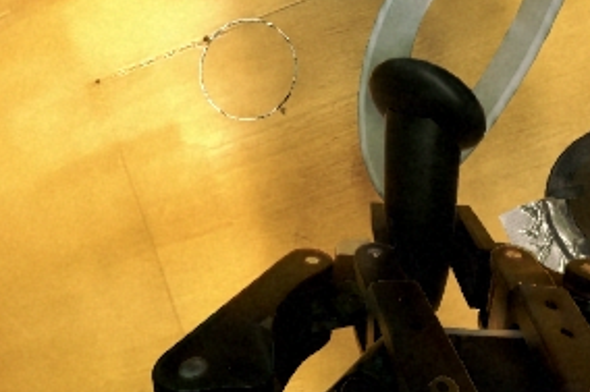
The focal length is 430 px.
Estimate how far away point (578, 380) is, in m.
0.075
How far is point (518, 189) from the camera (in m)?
0.321
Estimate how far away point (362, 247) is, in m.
0.127
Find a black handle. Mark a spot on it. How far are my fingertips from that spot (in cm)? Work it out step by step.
Where the fingertips would meet: at (413, 227), depth: about 17.1 cm
Black handle: at (393, 110), depth: about 14.0 cm
Ahead = object depth - fingertip depth = 14.0 - 17.1 = -3.1 cm
Right of the fingertips: about -1.4 cm
Down from the fingertips: about -3.9 cm
Distance = sqrt(ahead^2 + right^2 + down^2) = sqrt((-3.1)^2 + (-1.4)^2 + (-3.9)^2) = 5.2 cm
